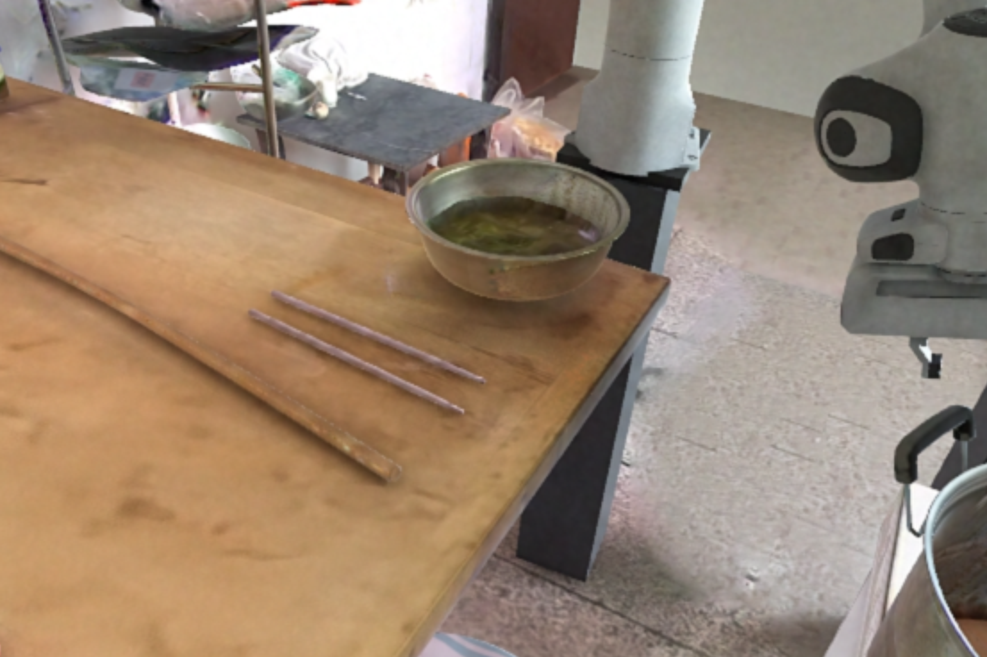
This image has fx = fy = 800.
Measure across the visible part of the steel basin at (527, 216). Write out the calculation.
Real size ≈ 19.8 cm
Edge pixels: (419, 229), (624, 229)
Apparent size = 624 - 419 = 205 px
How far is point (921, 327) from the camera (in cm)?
68.3
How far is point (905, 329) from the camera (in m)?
0.69
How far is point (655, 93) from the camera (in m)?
0.98
